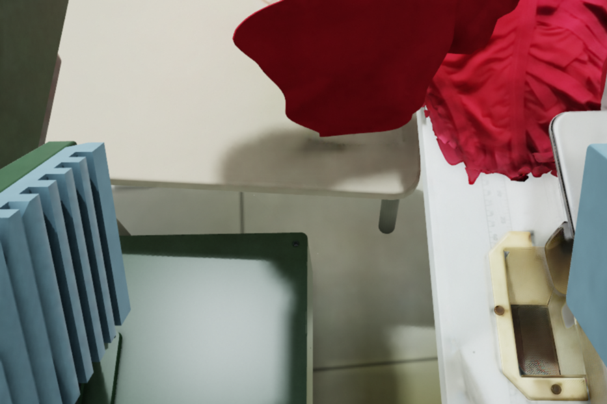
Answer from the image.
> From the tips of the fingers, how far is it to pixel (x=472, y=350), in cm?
44.5
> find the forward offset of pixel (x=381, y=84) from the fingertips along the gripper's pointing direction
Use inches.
11.5
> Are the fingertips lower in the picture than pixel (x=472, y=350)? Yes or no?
No.
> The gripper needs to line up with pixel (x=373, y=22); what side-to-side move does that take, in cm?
1.6 to the right
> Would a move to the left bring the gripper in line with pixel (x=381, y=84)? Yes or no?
No.
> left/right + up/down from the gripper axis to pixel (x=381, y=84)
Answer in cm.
2.2 to the right / 3.8 down
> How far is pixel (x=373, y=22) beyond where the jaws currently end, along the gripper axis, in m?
0.269
